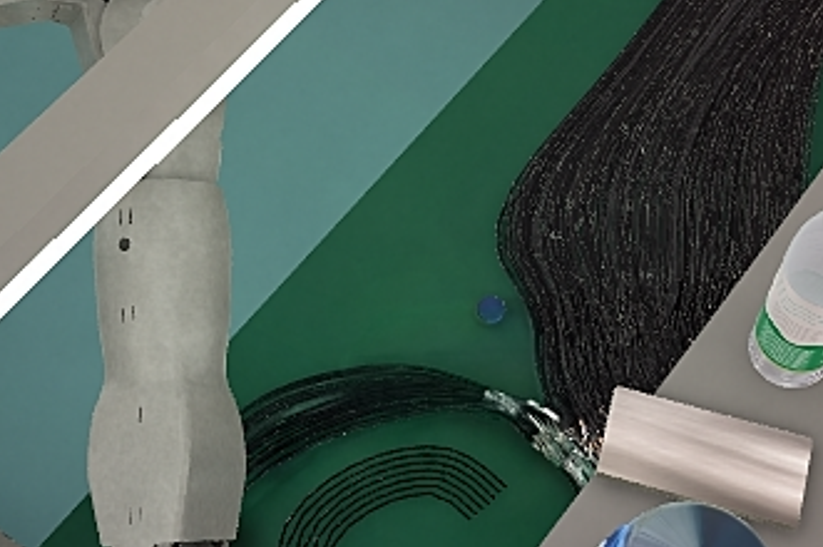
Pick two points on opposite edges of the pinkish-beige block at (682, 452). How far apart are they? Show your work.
Actual span ≈ 15.3 cm
Edges: (604, 431), (805, 485)
Apparent span = √((805 - 604)² + (485 - 431)²) = 208 px
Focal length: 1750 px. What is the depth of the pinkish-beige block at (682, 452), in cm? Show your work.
Depth = focal length × actual span / apparent span = 1750 × 15.3 / 208 = 128.7 cm
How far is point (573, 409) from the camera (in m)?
1.812
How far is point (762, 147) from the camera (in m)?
2.002
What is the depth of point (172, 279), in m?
1.321
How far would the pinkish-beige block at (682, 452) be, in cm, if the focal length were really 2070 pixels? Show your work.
Depth = focal length × actual span / apparent span = 2070 × 15.3 / 208 = 152.3 cm
